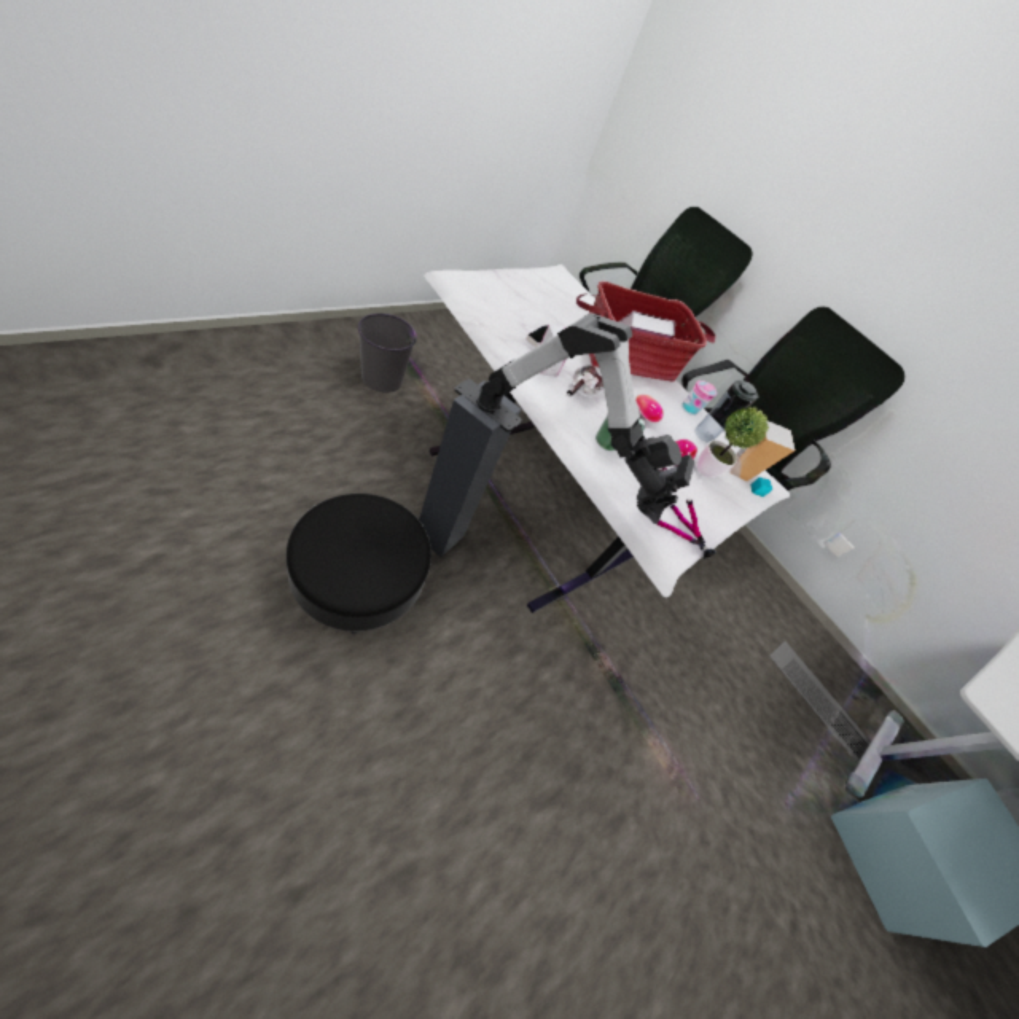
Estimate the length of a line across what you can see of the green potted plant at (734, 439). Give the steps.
Physical size ≈ 23.1 cm
Endpoints: (700, 473), (760, 414)
Size in pixels = √((760 - 700)² + (473 - 414)²) = 84 px
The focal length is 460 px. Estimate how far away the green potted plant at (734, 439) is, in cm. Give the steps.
Depth = focal length × physical size / size in pixels = 460 × 23.1 / 84 = 126.5 cm
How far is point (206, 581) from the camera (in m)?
1.48
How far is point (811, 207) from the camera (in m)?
1.78
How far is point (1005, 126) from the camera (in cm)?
136.3
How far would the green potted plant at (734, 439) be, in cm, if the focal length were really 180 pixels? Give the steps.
Depth = focal length × physical size / size in pixels = 180 × 23.1 / 84 = 49.5 cm
